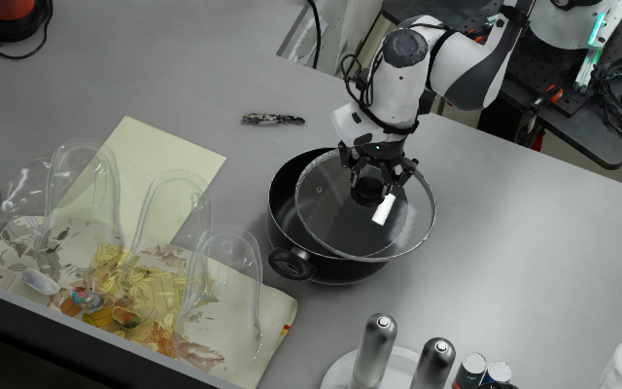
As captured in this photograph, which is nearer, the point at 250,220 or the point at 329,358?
the point at 329,358

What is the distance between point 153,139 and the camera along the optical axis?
7.748ft

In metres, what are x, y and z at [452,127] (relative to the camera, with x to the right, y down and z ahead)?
(0.274, -0.129, 2.470)

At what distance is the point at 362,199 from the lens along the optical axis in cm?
215.0

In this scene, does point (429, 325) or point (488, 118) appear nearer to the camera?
point (429, 325)

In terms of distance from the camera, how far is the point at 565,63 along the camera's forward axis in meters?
2.563

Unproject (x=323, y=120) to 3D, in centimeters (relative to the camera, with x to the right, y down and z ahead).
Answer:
(2.3, -14.3, 244.4)

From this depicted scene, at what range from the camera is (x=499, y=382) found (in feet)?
5.809

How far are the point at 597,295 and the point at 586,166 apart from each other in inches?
58.09

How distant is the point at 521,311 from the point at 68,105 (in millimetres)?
918

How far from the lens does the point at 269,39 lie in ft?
8.408

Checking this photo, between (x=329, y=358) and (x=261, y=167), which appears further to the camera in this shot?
(x=261, y=167)

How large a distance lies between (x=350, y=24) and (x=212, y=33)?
36.56 inches

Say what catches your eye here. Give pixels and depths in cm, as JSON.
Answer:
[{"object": "dark small shaker", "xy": [468, 370], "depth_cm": 203.0}, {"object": "clear container", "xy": [95, 237], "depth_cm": 209.2}]

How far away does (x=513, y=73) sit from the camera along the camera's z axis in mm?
2531

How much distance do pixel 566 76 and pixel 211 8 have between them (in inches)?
28.66

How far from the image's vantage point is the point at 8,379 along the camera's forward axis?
295.6 centimetres

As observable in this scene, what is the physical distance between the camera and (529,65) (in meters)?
2.549
